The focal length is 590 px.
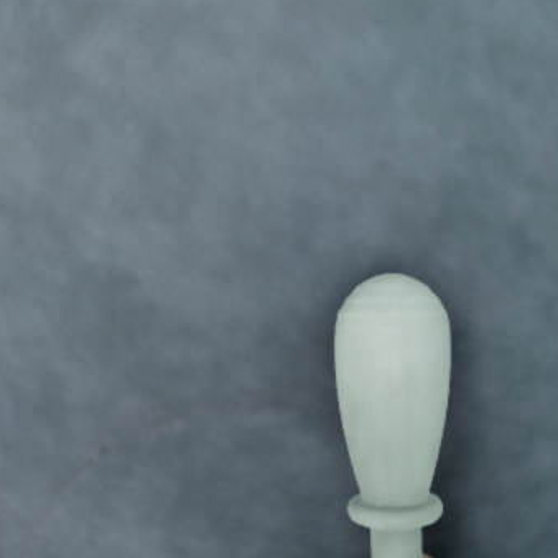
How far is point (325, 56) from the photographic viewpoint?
0.533 feet

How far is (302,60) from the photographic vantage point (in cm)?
16.4

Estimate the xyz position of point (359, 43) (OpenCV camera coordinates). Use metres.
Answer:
(0.021, -0.068, 0.161)

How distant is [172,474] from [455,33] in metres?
0.17

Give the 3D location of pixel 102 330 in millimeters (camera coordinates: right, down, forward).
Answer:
(-57, 15, 185)

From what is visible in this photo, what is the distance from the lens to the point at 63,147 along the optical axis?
0.18 meters

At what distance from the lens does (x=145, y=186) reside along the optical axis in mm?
176

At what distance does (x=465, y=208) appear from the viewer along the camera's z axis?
16.4 cm

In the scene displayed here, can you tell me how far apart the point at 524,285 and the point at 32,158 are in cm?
16.0

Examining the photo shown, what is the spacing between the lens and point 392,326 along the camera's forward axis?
143 millimetres

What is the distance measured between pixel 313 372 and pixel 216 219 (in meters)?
0.06

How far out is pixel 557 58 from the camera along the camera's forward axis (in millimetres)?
153

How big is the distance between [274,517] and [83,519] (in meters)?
0.07

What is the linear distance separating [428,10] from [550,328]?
0.340 ft

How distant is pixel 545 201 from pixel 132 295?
0.13 meters

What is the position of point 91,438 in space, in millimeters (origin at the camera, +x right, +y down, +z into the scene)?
(-67, 53, 193)

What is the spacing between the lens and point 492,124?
0.16 m

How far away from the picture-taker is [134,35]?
0.17 metres
